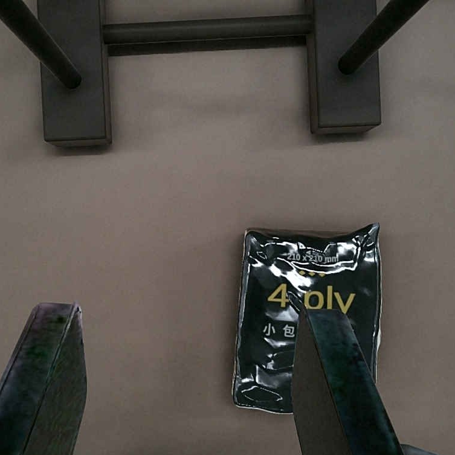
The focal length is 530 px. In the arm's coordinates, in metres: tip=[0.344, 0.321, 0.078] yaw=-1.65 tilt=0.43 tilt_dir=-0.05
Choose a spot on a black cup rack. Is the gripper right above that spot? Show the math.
Black cup rack: pixel (83, 36)
Going straight down, the gripper lands at: (198, 279)
Offset right in the picture ~ -0.045 m
Offset up in the picture ~ 0.098 m
Picture right, in the arm's axes = (cos(yaw), sin(yaw)) = (cos(-1.65), sin(-1.65)) = (-0.079, -0.997)
Picture up, in the arm's axes = (-sin(yaw), cos(yaw)) = (0.997, -0.079)
Move = offset right * picture right + offset up * picture up = -0.045 * (-0.079, -0.997) + 0.098 * (0.997, -0.079) = (0.101, 0.037) m
Target = tip + move = (0.344, 0.321) + (0.101, 0.037) = (0.445, 0.358) m
Length of the move = sqrt(0.101**2 + 0.037**2) = 0.108 m
Lined up (within 0.02 m)? 0.108 >= 0.02, so no
